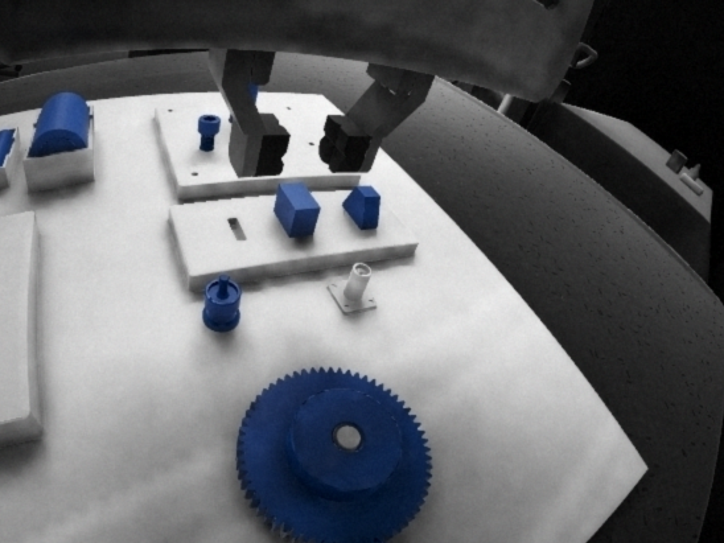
The small blue stepped cylinder located at (213, 313) — how wide is it in reality (centimetres)? Answer: 1.3
I want to know how far the large blue gear located at (301, 410) is from the camera. Give it in centimetres. Answer: 11.8
Which is nearer to us in this shot, the small blue stepped cylinder located at (213, 313) or the thin blue rod? Answer: small blue stepped cylinder
Camera-to-thick blue cylinder located at (70, 124) range (centimetres)? Answer: 16.9
